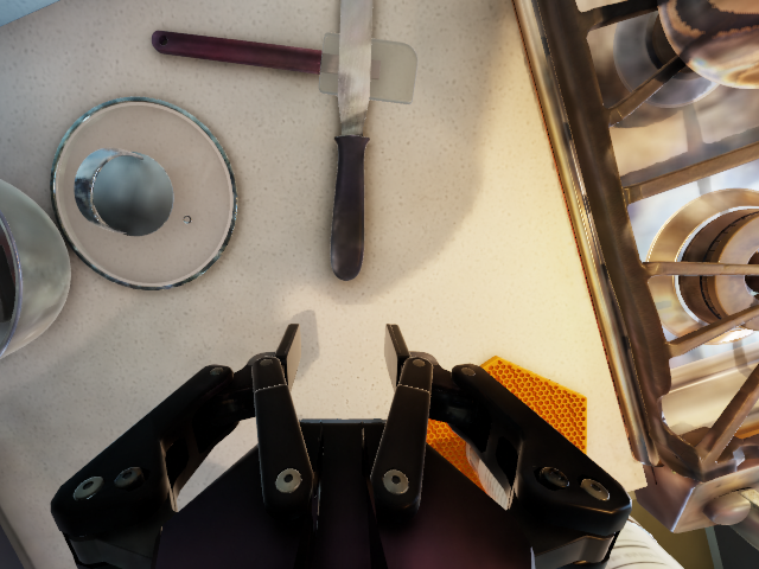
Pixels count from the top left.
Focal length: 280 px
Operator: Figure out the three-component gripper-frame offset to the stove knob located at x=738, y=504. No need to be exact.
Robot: That's 14 inches right, 8 inches down and 1 inch forward.
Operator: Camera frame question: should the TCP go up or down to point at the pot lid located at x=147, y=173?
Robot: It has to go up to point at the pot lid.
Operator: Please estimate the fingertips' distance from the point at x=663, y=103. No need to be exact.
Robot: 15 inches.
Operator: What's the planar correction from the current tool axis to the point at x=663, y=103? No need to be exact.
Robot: The sideways and vertical offset from the gripper's axis to the point at x=663, y=103 is 12 inches right and 6 inches up.
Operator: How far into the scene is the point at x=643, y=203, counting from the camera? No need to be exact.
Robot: 11 inches from the camera.
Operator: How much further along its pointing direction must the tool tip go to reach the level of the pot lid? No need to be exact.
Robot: Approx. 4 inches.
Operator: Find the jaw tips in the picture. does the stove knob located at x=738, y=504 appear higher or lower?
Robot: The stove knob located at x=738, y=504 is lower in the picture.
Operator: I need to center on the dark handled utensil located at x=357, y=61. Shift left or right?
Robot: Right, judging by the image.
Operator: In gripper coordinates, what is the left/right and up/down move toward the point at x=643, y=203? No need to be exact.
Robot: The in-plane displacement from the gripper axis to the point at x=643, y=203 amounts to 12 inches right and 3 inches up.
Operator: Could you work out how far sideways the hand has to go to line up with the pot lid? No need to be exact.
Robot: 7 inches left, approximately.
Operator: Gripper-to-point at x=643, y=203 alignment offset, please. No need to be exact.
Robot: Needs 12 inches right and 3 inches up to point at the point at x=643, y=203.
